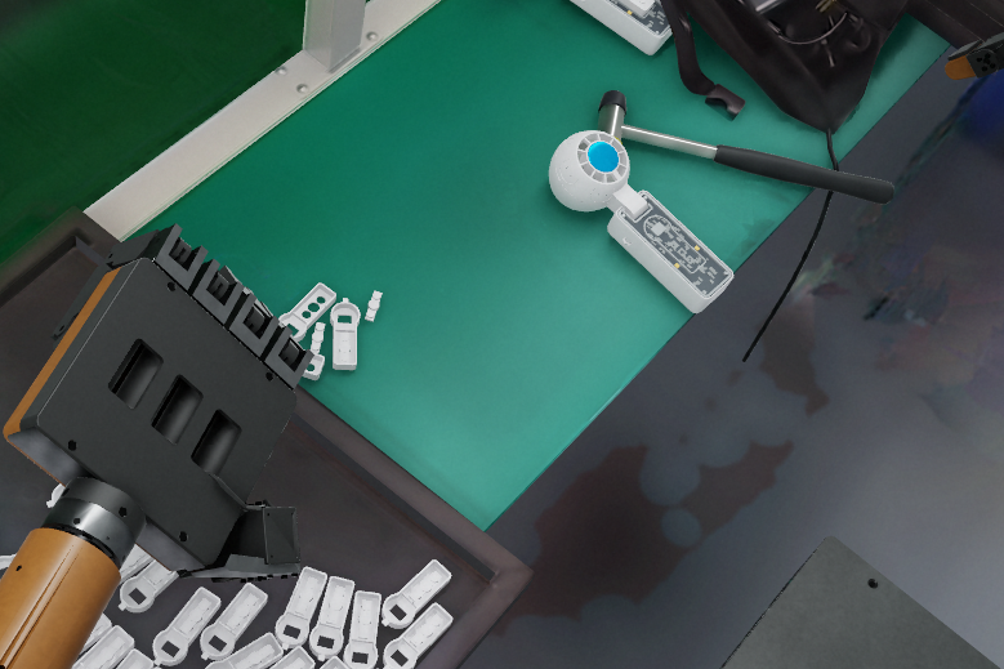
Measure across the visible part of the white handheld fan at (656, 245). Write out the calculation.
Actual size ~ 17.1 cm
Endpoints: (562, 142), (709, 304)
Apparent size = sqrt((709 - 562)**2 + (304 - 142)**2) = 219 px
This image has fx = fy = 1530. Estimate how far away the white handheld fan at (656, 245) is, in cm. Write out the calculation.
Depth = focal length * actual size / apparent size = 1530 * 17.1 / 219 = 119.5 cm
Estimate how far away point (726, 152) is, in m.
1.266
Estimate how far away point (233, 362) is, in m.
0.845
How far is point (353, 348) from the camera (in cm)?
112.9
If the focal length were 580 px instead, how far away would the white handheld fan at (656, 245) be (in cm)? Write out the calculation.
Depth = focal length * actual size / apparent size = 580 * 17.1 / 219 = 45.3 cm
